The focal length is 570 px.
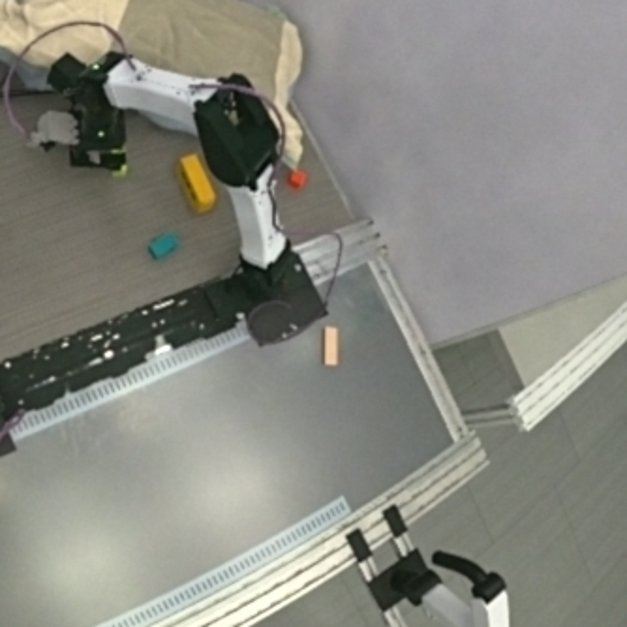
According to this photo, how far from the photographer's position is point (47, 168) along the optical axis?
96.6cm

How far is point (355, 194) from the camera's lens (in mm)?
1233

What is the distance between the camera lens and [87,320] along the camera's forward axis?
0.940 meters

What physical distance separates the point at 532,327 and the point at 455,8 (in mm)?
815

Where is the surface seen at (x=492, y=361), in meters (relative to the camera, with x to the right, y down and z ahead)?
(0.728, 0.201, 2.234)

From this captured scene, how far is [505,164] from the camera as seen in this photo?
0.862 meters

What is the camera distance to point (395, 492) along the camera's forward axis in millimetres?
1105

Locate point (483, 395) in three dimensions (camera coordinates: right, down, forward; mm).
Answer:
(673, 328, 2177)

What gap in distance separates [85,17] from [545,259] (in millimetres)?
860

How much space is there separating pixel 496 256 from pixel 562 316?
0.558 m

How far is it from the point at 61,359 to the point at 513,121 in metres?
0.839

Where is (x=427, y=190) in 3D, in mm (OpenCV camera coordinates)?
(216, -229, 1042)

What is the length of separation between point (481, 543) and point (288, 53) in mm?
1847

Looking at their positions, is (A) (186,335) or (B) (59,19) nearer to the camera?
(B) (59,19)

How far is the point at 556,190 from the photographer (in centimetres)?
80.1

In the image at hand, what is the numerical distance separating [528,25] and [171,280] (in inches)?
29.23

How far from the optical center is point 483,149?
0.888 m

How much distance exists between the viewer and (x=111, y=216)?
3.273 feet

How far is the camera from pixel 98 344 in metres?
0.937
